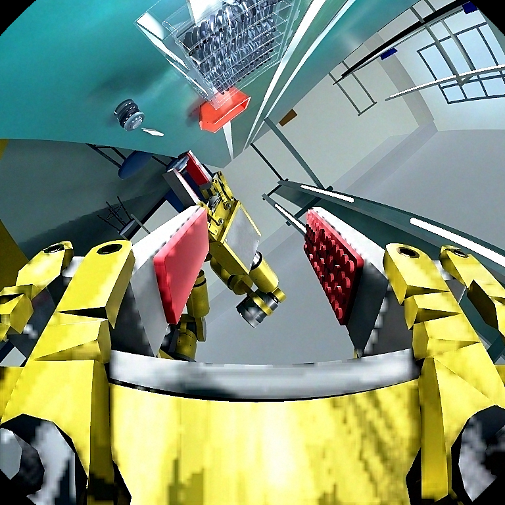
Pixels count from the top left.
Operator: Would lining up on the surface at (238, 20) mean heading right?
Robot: Nope
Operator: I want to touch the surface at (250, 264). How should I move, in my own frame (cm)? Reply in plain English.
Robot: Relative to the jaws and in their own frame, the surface at (250, 264) is 0.7 cm left, 14.6 cm down and 25.8 cm forward.
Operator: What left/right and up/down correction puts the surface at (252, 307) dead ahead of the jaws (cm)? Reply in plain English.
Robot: Centering the claw on the surface at (252, 307) means moving it 0.2 cm left and 27.5 cm down.
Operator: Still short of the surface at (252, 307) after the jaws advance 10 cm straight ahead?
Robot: Yep
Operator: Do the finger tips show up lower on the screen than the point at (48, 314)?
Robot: Nope.
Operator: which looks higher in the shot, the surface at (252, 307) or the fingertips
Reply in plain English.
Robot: In the shot, the fingertips appear higher than the surface at (252, 307).
